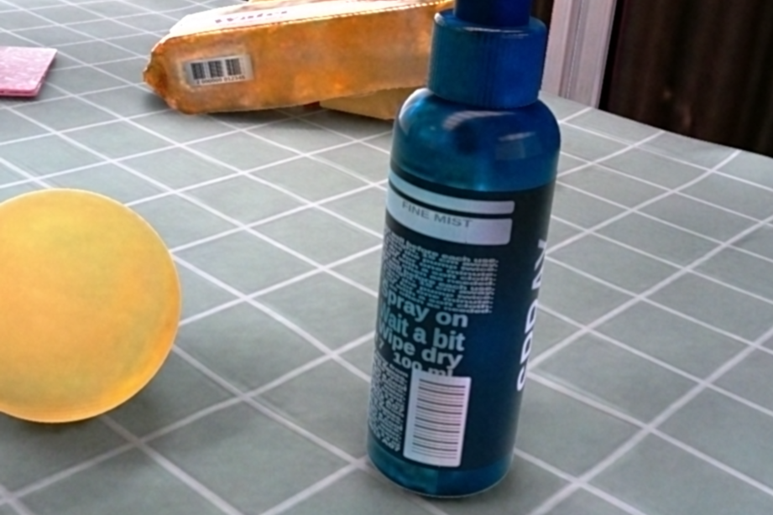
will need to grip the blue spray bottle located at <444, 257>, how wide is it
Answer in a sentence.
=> The real width of the blue spray bottle located at <444, 257> is roughly 1.5 inches.
